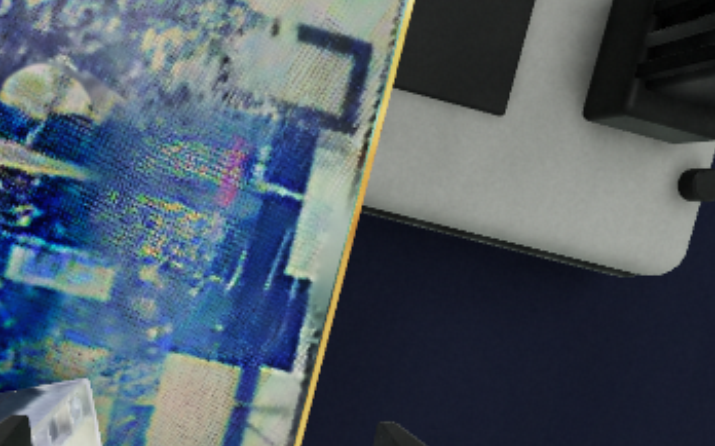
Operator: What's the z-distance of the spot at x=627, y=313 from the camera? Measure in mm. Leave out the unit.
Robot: 1153
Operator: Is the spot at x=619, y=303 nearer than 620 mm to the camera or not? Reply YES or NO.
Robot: NO.
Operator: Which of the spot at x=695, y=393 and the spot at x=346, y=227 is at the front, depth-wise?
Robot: spot at x=346, y=227
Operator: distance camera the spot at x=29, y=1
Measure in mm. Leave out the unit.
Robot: 236
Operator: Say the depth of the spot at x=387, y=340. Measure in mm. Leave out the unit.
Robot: 1058
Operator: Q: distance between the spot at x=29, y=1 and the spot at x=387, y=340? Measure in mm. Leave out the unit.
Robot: 873
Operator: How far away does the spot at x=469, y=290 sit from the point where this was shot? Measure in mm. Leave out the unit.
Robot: 1086
